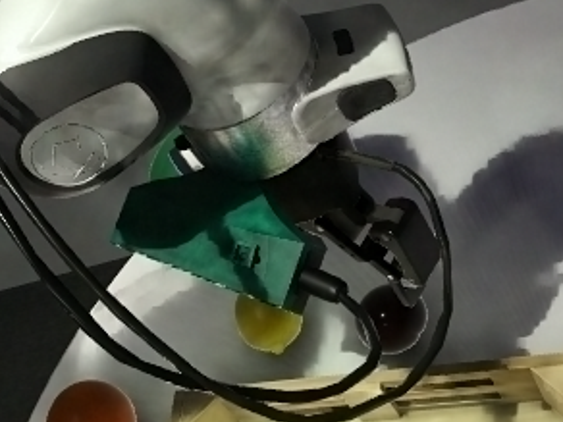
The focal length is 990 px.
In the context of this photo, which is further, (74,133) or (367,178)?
(367,178)

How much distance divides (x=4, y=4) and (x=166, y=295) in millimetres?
447

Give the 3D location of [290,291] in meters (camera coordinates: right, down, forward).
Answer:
(0.004, 0.041, 0.502)

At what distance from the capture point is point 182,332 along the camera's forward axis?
2.767 feet

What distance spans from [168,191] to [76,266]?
190 mm

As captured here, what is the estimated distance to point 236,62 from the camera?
0.488 meters

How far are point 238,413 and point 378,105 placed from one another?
0.999ft

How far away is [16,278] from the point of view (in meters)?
2.059

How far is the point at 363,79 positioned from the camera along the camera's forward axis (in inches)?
20.57

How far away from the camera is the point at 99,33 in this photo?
453 millimetres

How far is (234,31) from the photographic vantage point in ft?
1.552

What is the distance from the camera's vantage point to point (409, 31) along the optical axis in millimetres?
1546

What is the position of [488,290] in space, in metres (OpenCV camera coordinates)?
(0.155, 0.059, 0.747)

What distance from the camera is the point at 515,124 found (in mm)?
832

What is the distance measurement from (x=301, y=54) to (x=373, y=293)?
0.861 feet

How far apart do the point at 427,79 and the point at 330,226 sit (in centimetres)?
33.1

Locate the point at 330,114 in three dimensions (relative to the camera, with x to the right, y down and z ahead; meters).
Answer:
(0.026, -0.051, 0.532)

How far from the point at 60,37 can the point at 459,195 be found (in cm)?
44.0

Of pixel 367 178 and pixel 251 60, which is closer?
pixel 251 60

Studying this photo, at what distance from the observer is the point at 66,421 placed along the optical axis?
0.744 meters
